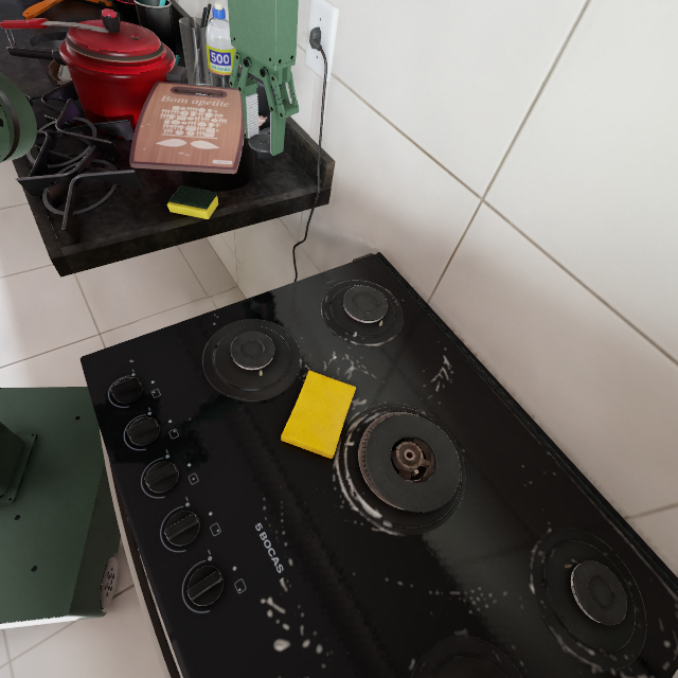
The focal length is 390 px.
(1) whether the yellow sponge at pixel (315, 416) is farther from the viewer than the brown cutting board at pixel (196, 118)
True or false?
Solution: false
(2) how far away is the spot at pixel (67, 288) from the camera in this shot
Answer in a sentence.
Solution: The depth of the spot at pixel (67, 288) is 173.0 cm.
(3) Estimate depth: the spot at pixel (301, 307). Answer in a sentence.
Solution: In camera coordinates, the spot at pixel (301, 307) has a depth of 72.9 cm.
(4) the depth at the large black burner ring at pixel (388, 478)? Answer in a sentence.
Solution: Along the camera's viewing axis, the large black burner ring at pixel (388, 478) is 53.8 cm out.
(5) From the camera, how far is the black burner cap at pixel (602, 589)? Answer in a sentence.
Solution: The black burner cap at pixel (602, 589) sits 50.9 cm from the camera.
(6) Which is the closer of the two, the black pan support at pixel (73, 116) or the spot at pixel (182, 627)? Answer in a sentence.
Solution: Comparing how far the black pan support at pixel (73, 116) and the spot at pixel (182, 627) are from the camera, the nearer is the spot at pixel (182, 627).
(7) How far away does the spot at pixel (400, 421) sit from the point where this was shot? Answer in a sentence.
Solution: The spot at pixel (400, 421) lies at roughly 59.2 cm from the camera.
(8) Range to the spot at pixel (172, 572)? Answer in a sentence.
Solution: From where the picture was taken, the spot at pixel (172, 572) is about 46.6 cm away.
